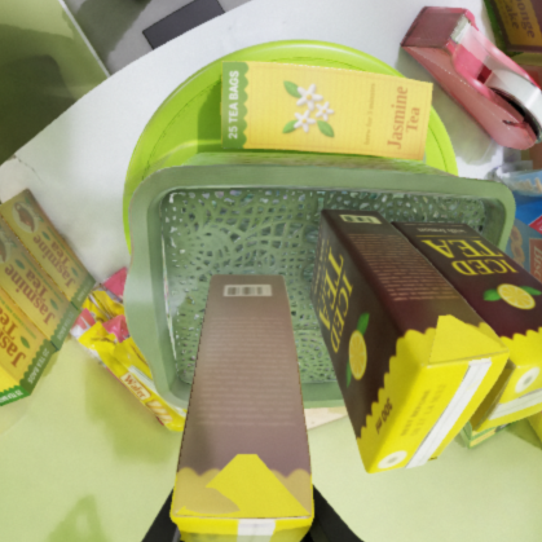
Query: I need the distance between the fingertips and the tape at (483, 51). Give it in meters.
Result: Around 0.351 metres to the tape at (483, 51).
Query: For alignment with the perforated plastic container at (142, 203), how should the TCP move sideways and vertically in the tool frame? Give it in meters.
Result: You'd go 0.048 metres left and 0.077 metres up.
Query: Estimate the straight-line distance from the gripper tips to the tea box at (329, 115). Give it in meters.
Result: The tea box at (329, 115) is 0.201 metres away.
Query: What's the range from the camera to the perforated plastic container at (142, 203)? Give it in meters.
Result: Estimated at 0.181 metres.
